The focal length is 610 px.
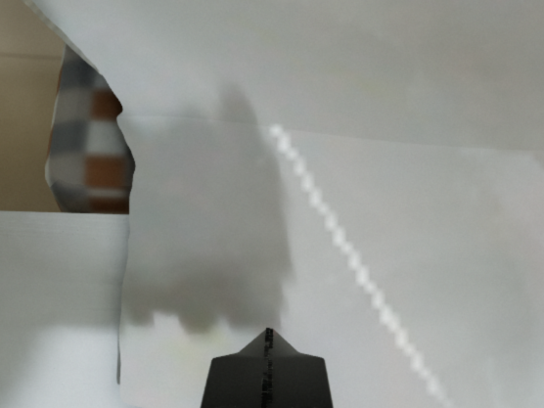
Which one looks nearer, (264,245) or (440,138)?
(264,245)

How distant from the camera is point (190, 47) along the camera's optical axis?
23.4 cm

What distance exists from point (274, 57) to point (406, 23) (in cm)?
6.9

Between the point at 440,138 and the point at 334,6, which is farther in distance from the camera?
the point at 334,6

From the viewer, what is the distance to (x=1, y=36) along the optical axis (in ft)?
3.789

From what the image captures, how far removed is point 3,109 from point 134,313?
1.018 m

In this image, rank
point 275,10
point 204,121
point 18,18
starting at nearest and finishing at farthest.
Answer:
point 204,121 < point 275,10 < point 18,18

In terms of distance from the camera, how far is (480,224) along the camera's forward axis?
0.219 m

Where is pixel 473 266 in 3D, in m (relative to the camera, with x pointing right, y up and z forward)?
(0.071, -0.022, 0.213)

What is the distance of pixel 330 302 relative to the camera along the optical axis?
20.0 centimetres

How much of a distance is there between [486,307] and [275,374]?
0.365 ft

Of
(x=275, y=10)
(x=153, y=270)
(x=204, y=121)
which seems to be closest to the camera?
(x=153, y=270)

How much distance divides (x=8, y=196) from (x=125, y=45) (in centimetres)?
88.5

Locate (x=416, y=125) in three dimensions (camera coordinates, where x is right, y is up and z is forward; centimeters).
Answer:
(5.5, 3.0, 23.3)

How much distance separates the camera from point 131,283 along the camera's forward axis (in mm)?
197

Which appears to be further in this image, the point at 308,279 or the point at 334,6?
the point at 334,6

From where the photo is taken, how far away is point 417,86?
244mm

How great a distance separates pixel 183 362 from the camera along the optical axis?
186 millimetres

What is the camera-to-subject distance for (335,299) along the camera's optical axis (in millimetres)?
201

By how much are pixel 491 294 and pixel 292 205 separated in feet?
0.247

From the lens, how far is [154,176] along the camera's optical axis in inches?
8.42

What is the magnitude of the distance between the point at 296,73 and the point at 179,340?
0.372 ft

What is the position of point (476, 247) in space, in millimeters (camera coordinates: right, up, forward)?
(73, -15, 216)
